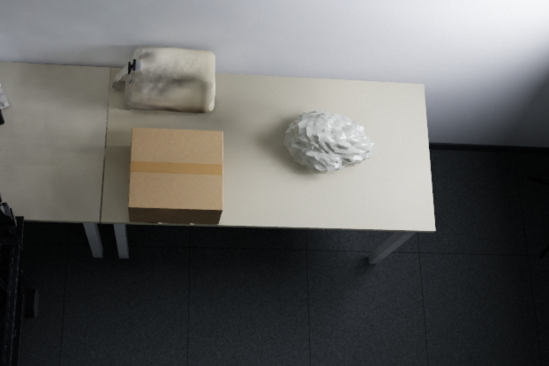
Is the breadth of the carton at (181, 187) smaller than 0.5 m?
Yes
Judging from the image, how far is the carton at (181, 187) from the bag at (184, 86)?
0.42 m
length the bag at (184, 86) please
0.43 m
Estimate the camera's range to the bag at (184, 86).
3.00 m
